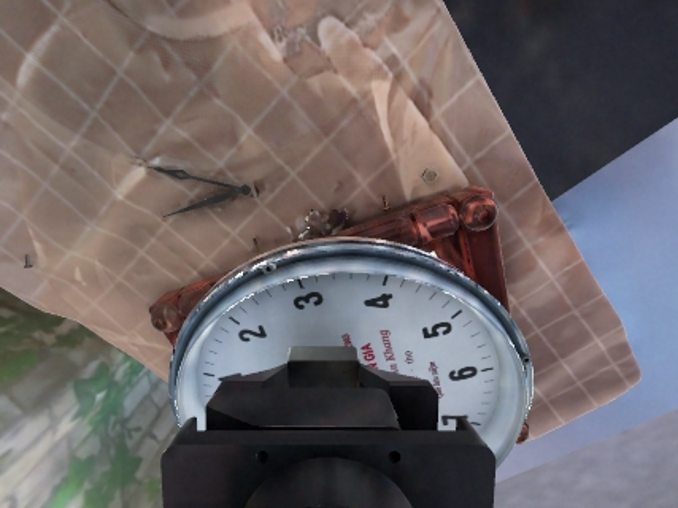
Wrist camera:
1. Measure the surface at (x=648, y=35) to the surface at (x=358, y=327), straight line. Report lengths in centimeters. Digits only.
57.1
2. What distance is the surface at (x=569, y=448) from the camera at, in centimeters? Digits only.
107.1
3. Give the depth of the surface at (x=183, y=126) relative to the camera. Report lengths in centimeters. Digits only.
19.7
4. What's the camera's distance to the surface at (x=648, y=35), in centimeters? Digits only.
40.8
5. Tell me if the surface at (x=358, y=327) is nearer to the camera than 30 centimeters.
yes
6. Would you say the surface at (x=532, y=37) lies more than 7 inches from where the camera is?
yes
